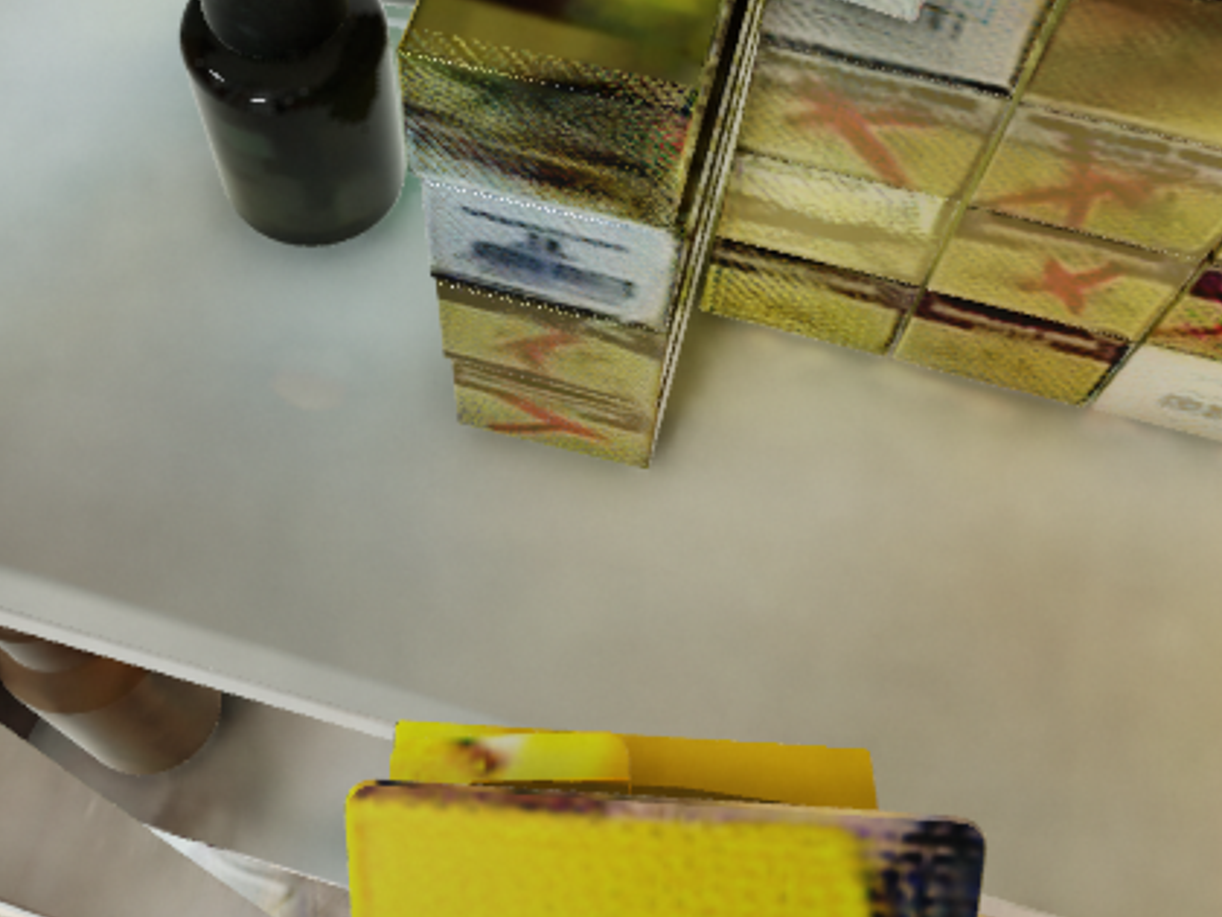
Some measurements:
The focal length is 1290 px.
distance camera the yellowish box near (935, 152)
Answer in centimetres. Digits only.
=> 25
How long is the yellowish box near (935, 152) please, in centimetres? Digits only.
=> 5
